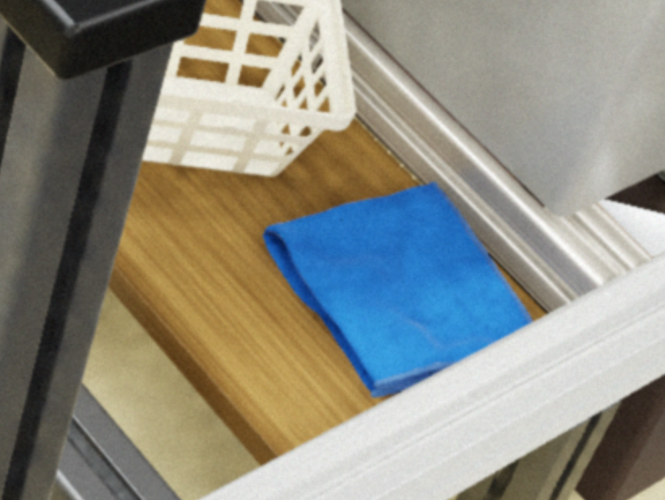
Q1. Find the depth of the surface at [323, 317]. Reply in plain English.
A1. Close to 105.2 cm.

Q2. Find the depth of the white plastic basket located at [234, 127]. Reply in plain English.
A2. Close to 107.3 cm.

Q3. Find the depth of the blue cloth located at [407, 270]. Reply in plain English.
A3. Close to 107.9 cm.

